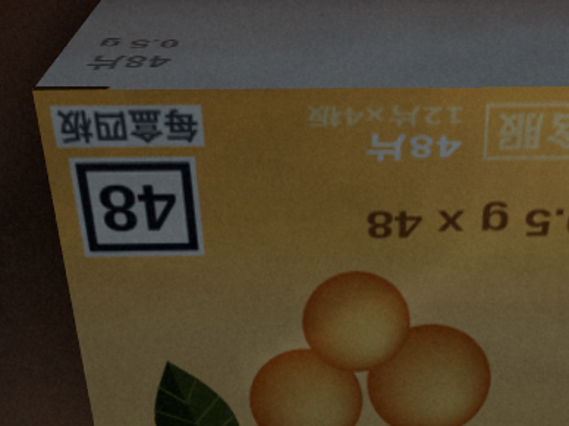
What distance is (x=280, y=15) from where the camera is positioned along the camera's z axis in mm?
101

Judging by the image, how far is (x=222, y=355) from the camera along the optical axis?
9.5cm

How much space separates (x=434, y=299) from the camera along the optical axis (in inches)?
3.57

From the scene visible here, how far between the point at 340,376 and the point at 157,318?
1.8 cm

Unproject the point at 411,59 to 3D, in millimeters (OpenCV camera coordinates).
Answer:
(11, -13, 88)

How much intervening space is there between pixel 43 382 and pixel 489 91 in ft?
0.27

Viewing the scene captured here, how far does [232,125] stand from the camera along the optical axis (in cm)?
8.4

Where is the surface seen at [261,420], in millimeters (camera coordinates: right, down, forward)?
(-2, 20, 98)

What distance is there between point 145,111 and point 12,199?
0.154 feet

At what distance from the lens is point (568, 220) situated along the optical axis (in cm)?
8.6

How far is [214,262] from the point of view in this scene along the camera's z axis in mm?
90

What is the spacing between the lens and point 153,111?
84mm

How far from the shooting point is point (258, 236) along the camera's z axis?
0.09m

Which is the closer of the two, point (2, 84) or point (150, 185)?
point (150, 185)

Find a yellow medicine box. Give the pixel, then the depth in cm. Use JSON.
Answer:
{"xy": [380, 173], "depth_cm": 8.5}
